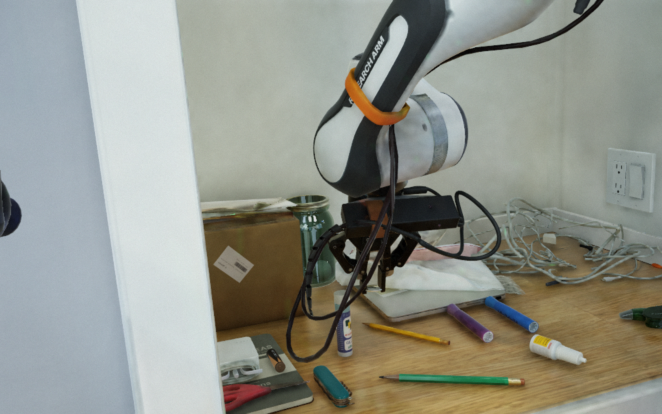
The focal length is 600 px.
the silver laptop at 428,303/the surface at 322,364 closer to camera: The surface at 322,364
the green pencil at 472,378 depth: 0.758m
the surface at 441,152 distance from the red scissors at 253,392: 0.372m
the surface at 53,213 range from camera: 0.394m
